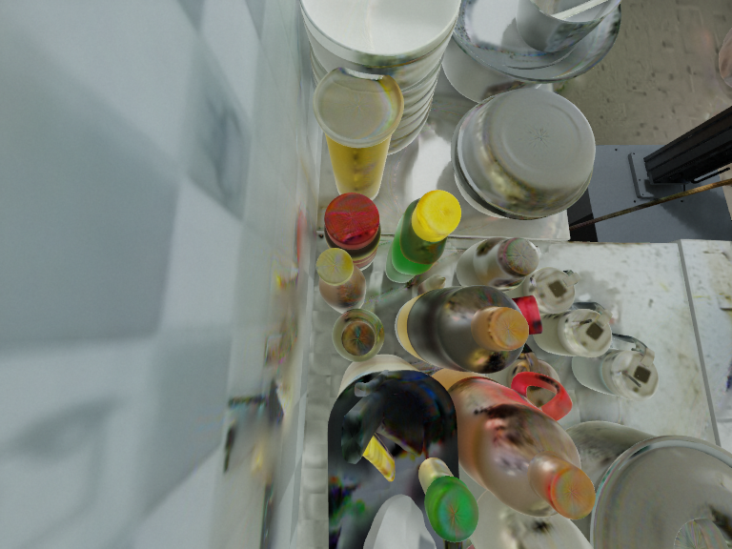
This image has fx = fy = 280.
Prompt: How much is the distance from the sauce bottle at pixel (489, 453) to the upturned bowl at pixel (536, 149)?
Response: 43.8 cm

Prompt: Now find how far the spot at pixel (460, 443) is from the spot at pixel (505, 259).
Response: 24.6 cm

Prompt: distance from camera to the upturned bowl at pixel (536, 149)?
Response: 44.9 cm

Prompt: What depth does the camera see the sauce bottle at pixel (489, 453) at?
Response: 26.5 cm

